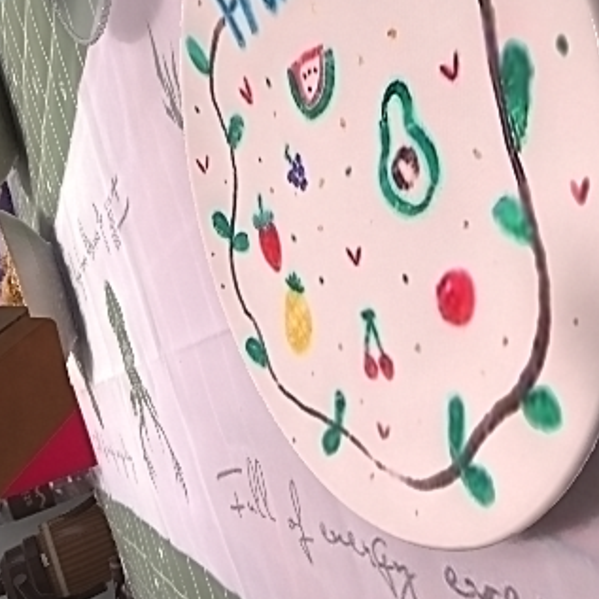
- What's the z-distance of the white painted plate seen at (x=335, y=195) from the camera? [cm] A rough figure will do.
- That's 13cm.
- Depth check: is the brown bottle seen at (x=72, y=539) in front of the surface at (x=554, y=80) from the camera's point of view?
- no
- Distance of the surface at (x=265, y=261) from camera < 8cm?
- no
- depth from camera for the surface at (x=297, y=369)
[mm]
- I'd estimate 162mm.
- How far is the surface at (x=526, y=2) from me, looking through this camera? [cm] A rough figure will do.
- The surface at (x=526, y=2) sits about 7cm away.
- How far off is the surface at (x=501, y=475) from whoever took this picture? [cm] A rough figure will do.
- Depth: 9cm.
